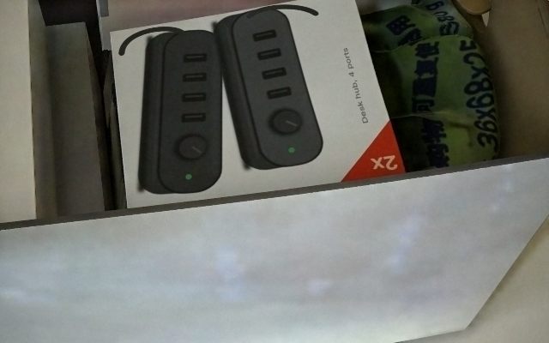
Q1. From where this photo was taken, how far away is the point at 140,178? Use centimetres. Round it.
A1. Depth: 44 centimeters.

Q2. From the camera, how far is the point at 199,173? Use centimetres. Round it.
A2. 44 centimeters from the camera.

Q3. How far is the point at 314,134 to the point at 199,173? Use centimetres. Round it.
A3. Best guess: 5 centimeters.

Q4. Need depth of the point at 496,131 from the camera. Use centimetres. Round it.
A4. The camera is 49 centimeters from the point at 496,131.

Q5. How far off is the point at 117,40 from whoever took this picture? Use centimetres. Round it.
A5. Estimated at 48 centimeters.

Q6. I need to know if the point at 314,134 is closer than 20 centimeters to the camera. (Y/N)
A6. N.

